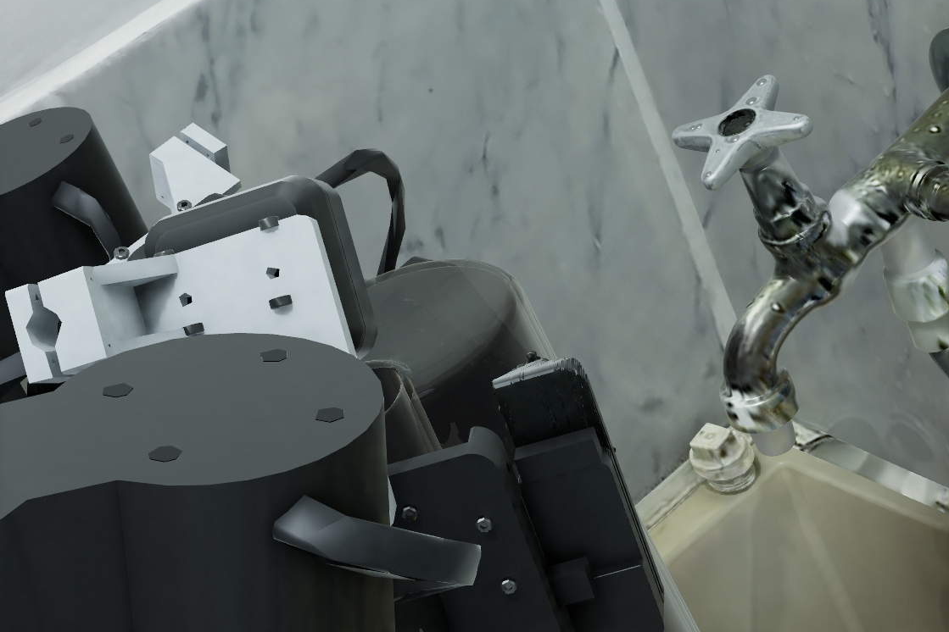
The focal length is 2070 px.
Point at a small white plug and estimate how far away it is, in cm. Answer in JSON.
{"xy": [730, 462], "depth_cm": 100.9}
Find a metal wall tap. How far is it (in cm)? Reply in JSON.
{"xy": [922, 158], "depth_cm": 71.0}
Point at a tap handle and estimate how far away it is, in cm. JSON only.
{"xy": [747, 136], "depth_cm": 67.2}
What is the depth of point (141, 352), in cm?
36.5
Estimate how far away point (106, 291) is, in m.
0.423
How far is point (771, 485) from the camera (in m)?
1.025
